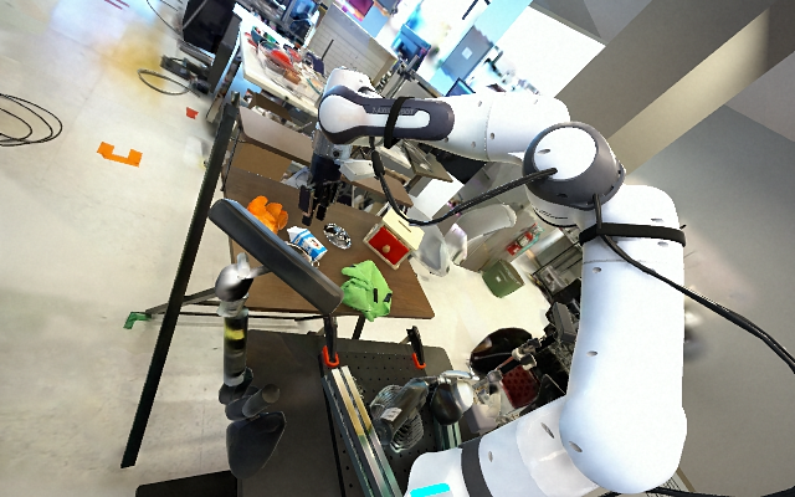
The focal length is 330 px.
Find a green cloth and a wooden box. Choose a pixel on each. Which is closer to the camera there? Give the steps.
Green cloth: at (369, 301), depth ≈ 89.9 cm
Wooden box: at (381, 239), depth ≈ 106.4 cm
Comparison: 89.9 < 106.4
Answer: green cloth
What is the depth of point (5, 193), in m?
1.143
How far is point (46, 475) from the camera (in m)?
0.817
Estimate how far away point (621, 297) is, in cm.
39.6
